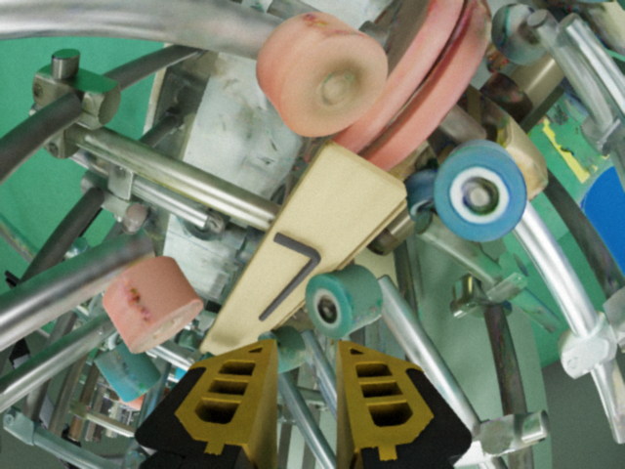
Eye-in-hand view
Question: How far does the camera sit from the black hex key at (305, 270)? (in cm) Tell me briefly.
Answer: Estimated at 20.1 centimetres.

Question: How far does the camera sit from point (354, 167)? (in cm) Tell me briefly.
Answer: Estimated at 14.9 centimetres.

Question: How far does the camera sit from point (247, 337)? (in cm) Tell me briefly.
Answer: Estimated at 30.6 centimetres.

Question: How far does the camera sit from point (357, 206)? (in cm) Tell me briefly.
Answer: Estimated at 16.7 centimetres.

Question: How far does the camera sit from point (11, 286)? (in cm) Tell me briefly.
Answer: Estimated at 38.5 centimetres.

